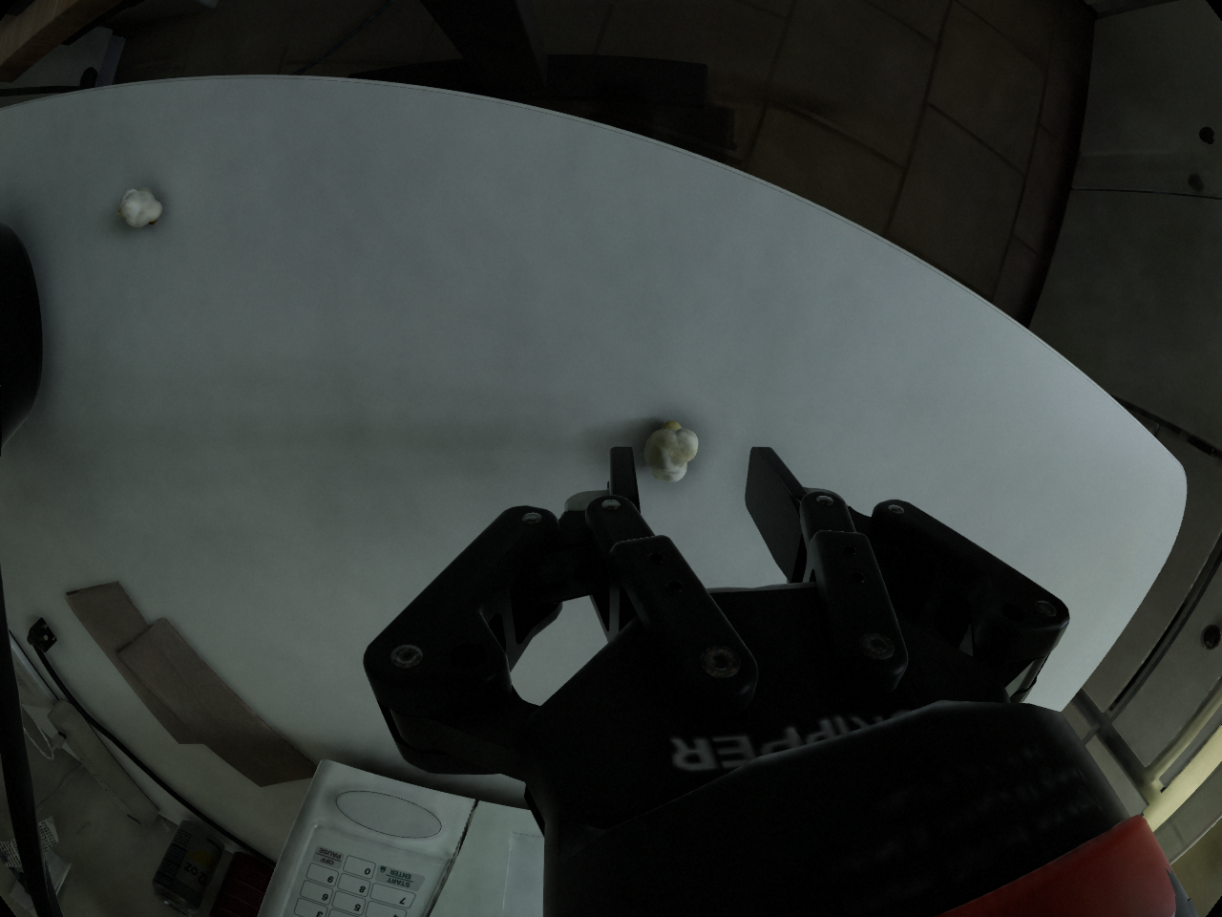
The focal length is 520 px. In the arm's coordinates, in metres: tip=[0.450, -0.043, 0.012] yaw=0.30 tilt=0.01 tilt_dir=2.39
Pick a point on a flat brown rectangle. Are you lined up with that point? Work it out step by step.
Flat brown rectangle: at (209, 696)
Spot straight below the gripper: (680, 452)
Offset right in the picture ≈ -0.307 m
Offset up in the picture ≈ -0.190 m
Picture right, in the arm's axes = (cos(yaw), sin(yaw)) = (cos(0.30), sin(0.30)) = (0.955, 0.296)
Picture up, in the arm's axes = (-sin(yaw), cos(yaw)) = (-0.296, 0.955)
Move = offset right × picture right + offset up × picture up = -0.307 × (0.955, 0.296) + (-0.190) × (-0.296, 0.955) = (-0.237, -0.272) m
Goal = tip + move = (0.450, -0.043) + (-0.237, -0.272) = (0.213, -0.315) m
Distance to move = √((-0.237)² + (-0.272)²) = 0.361 m
Lined up (within 0.02 m)? 0.361 ≥ 0.02, so no
